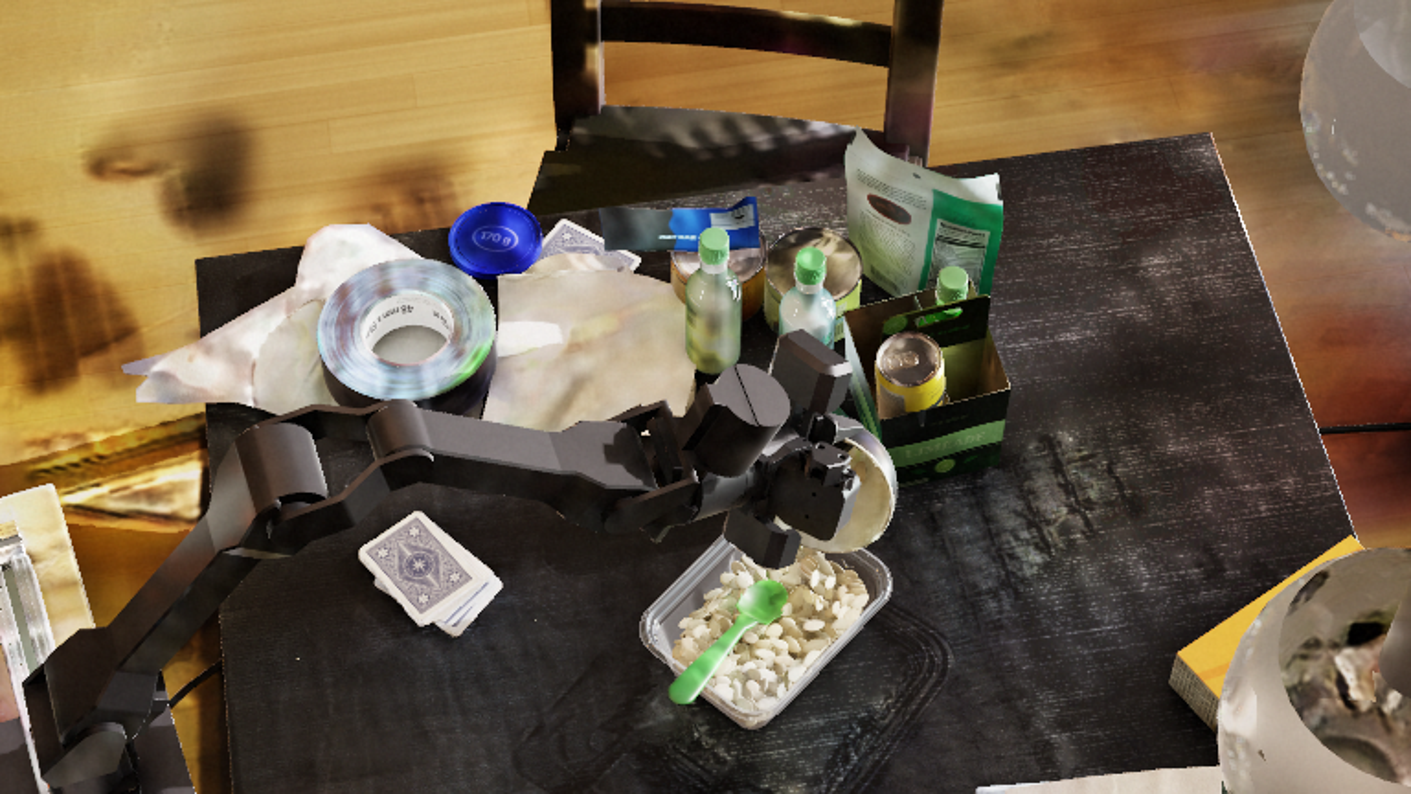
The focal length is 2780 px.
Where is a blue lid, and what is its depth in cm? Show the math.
Location: (507, 230)
Edge pixels: (448, 240), (543, 240)
Span in pixels = 543 − 448 = 95 px
True span ≈ 8.6 cm
Distance from the camera = focal length × true span ÷ span in pixels = 2780 × 8.6 ÷ 95 = 251.7 cm
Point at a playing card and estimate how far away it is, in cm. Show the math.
Location: (425, 578)
Edge pixels: (391, 589), (446, 541)
Span in pixels = √((446 − 391)² + (589 − 541)²) = 73 px
True span ≈ 6.3 cm
Distance from the camera = focal length × true span ÷ span in pixels = 2780 × 6.3 ÷ 73 = 239.9 cm
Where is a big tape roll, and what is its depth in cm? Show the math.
Location: (467, 375)
Edge pixels: (317, 328), (497, 340)
Span in pixels = √((497 − 317)² + (340 − 328)²) = 180 px
True span ≈ 15.6 cm
Distance from the camera = focal length × true span ÷ span in pixels = 2780 × 15.6 ÷ 180 = 240.9 cm
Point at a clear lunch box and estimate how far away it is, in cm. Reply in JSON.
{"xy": [665, 620], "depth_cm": 223.3}
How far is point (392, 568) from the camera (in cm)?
230.3
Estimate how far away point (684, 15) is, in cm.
289.3
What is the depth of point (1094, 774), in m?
2.21
